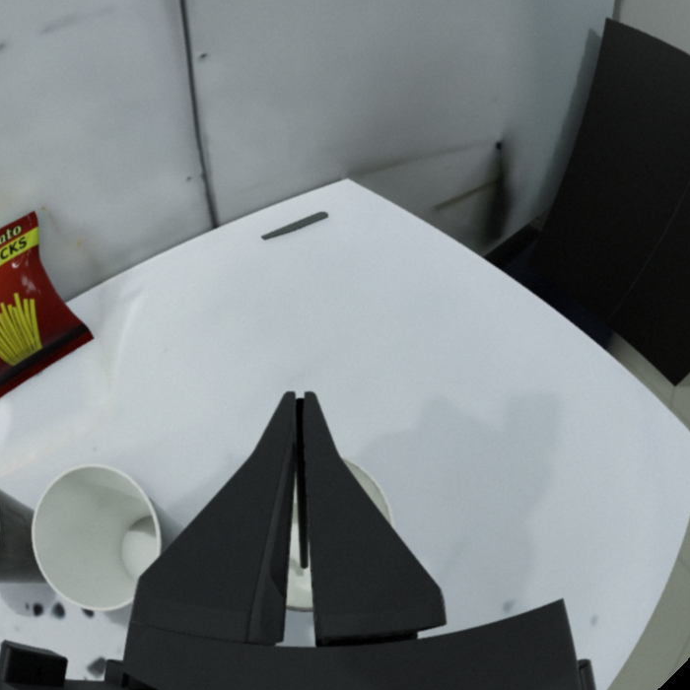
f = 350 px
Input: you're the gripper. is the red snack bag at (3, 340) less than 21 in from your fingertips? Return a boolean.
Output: True
